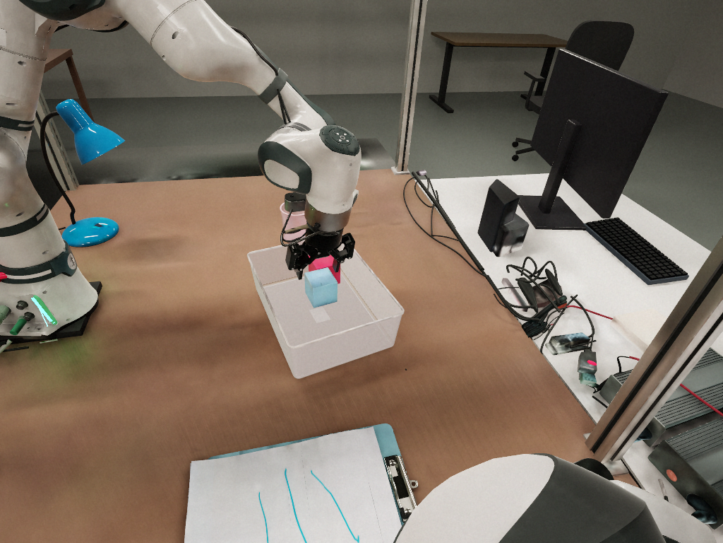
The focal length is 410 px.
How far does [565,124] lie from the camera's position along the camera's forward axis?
1.285 meters

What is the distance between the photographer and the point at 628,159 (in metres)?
1.001

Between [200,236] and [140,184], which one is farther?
[140,184]

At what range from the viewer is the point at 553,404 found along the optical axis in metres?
0.779

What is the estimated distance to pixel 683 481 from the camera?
0.650 m

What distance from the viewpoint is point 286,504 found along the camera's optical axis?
0.608 meters

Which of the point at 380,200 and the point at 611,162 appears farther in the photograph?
the point at 380,200

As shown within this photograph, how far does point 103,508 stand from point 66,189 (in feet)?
3.729

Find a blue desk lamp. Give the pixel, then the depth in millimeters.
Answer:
(87, 145), 921 millimeters

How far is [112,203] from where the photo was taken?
1303mm

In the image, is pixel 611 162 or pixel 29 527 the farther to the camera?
pixel 611 162

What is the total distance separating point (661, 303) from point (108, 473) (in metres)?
1.241

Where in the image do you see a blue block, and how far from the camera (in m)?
(318, 290), 0.929 m

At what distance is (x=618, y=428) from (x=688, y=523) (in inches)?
17.58

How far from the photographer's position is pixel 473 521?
126 millimetres

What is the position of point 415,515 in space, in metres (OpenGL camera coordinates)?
(0.020, -0.091, -0.153)

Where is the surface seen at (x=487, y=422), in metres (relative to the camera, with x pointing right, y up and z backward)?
(0.227, -0.272, -0.741)

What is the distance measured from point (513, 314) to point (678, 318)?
17.65 inches

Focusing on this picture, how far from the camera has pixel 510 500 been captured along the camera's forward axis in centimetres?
12.9
